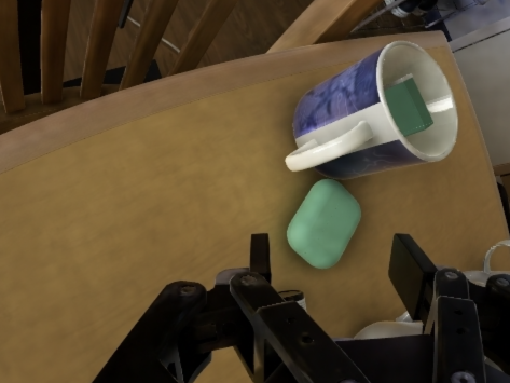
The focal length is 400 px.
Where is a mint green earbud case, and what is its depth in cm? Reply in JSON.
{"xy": [318, 213], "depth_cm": 26.2}
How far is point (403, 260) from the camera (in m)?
0.15
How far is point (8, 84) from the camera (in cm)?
30.5
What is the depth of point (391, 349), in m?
0.10
